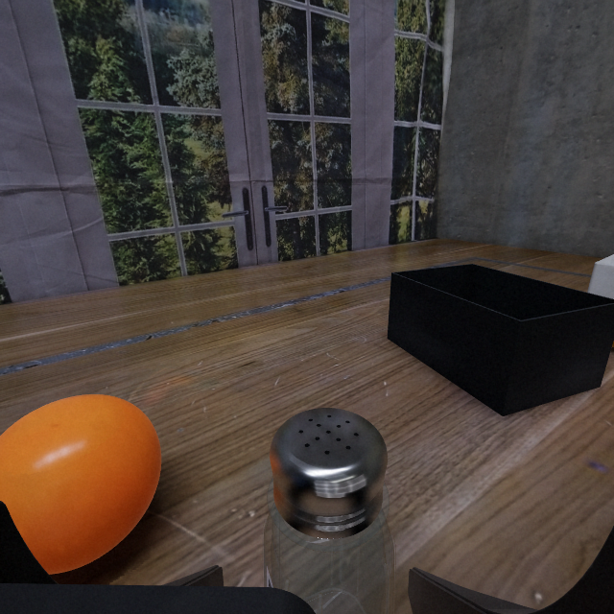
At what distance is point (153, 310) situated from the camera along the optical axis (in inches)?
20.49

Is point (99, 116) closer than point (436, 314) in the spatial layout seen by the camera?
No

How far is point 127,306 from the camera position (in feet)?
1.767

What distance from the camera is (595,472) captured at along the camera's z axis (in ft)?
0.730

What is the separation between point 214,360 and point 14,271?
411 mm

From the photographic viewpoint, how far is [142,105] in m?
0.594

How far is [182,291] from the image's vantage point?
2.012 ft

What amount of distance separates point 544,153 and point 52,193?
3.487 feet

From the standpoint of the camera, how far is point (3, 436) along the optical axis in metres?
0.156

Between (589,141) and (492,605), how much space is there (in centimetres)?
105.9

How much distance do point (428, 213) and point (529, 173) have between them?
29.8 cm

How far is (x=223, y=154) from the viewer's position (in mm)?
695

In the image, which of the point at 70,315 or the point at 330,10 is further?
the point at 330,10

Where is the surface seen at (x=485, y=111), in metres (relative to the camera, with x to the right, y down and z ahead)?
(0.493, -0.538, 0.995)

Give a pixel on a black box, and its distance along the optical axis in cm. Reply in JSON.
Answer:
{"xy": [447, 318], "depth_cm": 31.7}

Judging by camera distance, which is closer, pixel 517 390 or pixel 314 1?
pixel 517 390

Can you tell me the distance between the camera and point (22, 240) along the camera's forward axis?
1.794 feet

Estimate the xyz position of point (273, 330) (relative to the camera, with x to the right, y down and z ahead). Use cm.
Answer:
(-4.1, 2.9, 44.4)
